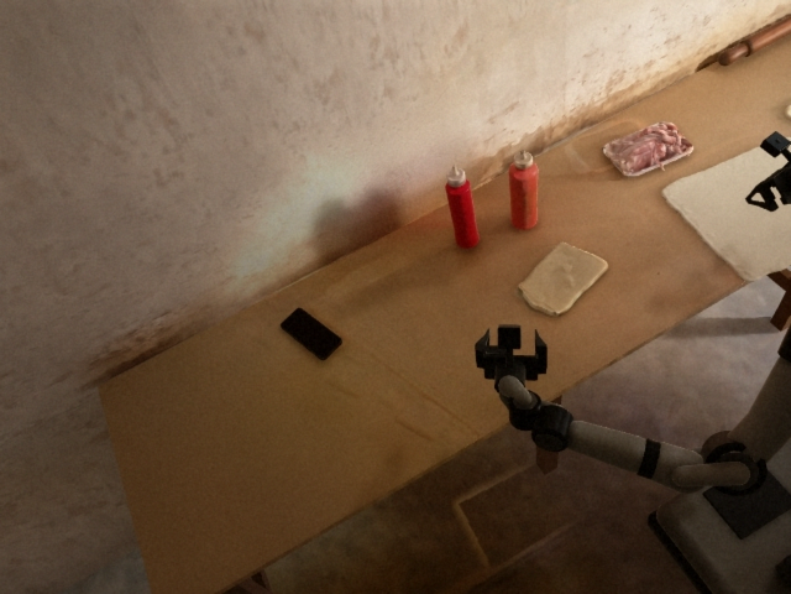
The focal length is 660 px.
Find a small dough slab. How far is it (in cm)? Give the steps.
Position in the image: (565, 276)
Opposite edges: (543, 259), (580, 295)
Span in pixels = sqrt((580 - 543)^2 + (295 - 259)^2) = 52 px
Actual span ≈ 13.1 cm
Depth = focal length * actual span / span in pixels = 660 * 13.1 / 52 = 166.3 cm
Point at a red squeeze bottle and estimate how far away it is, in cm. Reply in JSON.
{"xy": [466, 210], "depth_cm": 157.8}
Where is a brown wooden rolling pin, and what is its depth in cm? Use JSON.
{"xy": [766, 36], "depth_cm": 189.2}
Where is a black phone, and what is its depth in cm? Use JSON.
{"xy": [313, 340], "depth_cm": 160.6}
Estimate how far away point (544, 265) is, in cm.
161.0
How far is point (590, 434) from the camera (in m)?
1.104
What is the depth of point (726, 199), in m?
1.635
